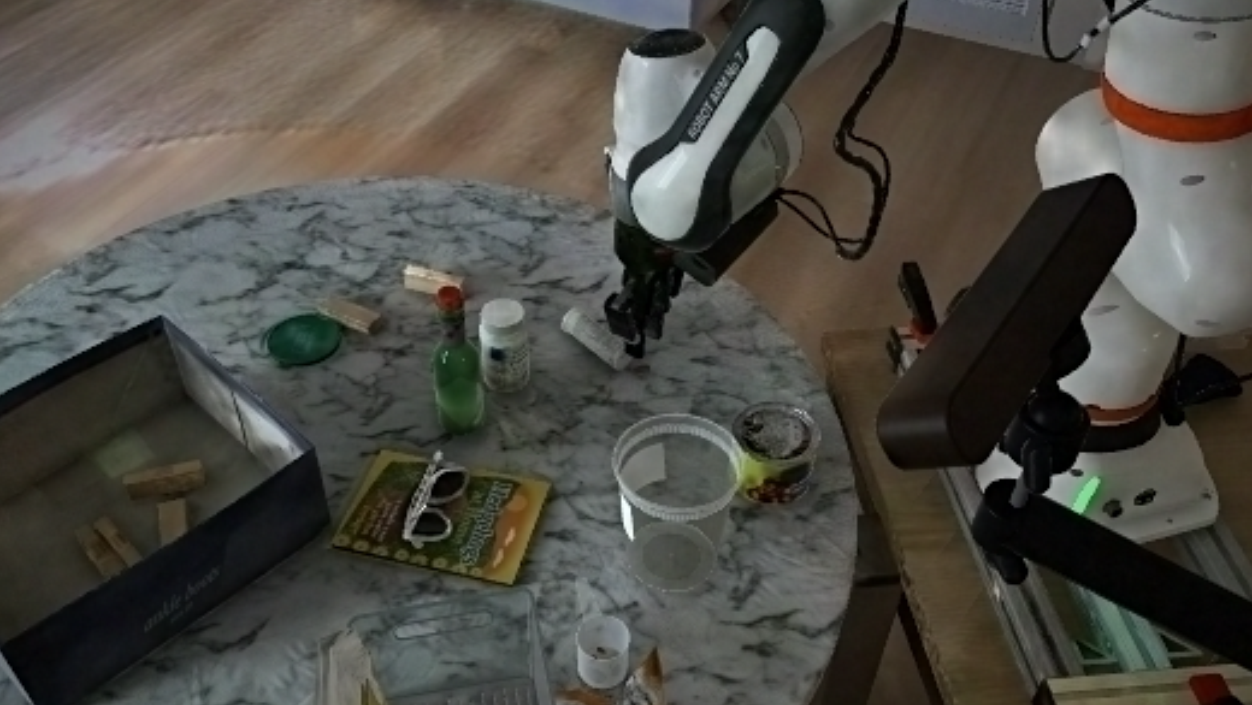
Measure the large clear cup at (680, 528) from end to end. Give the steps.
True size: about 16.6 cm
Edge pixels: (680, 414), (680, 591)
Size in the image = 591 - 414 = 177 px
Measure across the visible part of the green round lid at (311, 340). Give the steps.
True size: about 8.5 cm
Edge pixels: (267, 340), (341, 340)
Size in the image = 341 - 267 = 74 px
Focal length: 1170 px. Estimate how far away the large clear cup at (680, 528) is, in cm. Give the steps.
Distance from the camera = focal length * true size / size in the image = 1170 * 16.6 / 177 = 109.7 cm
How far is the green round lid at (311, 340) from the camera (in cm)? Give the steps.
Distance from the camera = focal length * true size / size in the image = 1170 * 8.5 / 74 = 134.4 cm
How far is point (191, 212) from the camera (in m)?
1.542
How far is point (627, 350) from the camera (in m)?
1.262
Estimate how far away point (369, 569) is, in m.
1.122
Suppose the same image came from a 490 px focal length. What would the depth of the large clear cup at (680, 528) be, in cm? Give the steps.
Distance from the camera = focal length * true size / size in the image = 490 * 16.6 / 177 = 46.0 cm
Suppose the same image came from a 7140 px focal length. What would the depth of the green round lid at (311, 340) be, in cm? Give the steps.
Distance from the camera = focal length * true size / size in the image = 7140 * 8.5 / 74 = 820.1 cm
